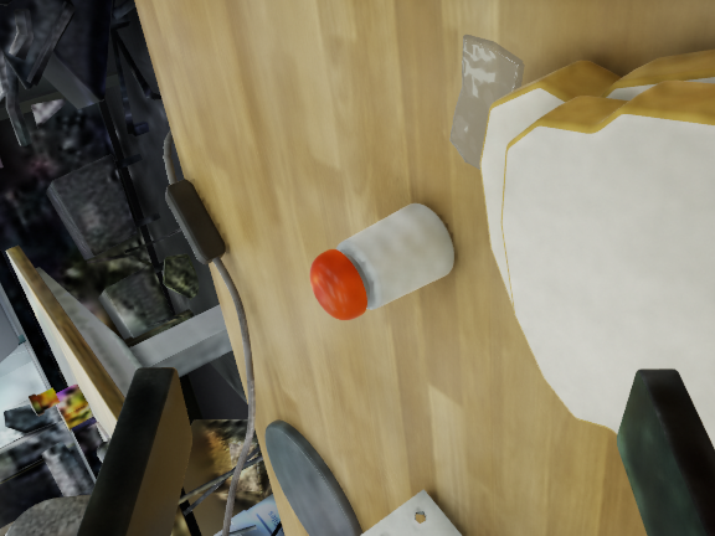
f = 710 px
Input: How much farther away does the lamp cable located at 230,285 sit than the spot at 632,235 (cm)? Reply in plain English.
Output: About 37.8 cm further away.
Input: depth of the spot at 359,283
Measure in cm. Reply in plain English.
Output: 27.5 cm from the camera.
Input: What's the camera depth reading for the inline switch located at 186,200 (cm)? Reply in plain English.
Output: Around 53.7 cm.
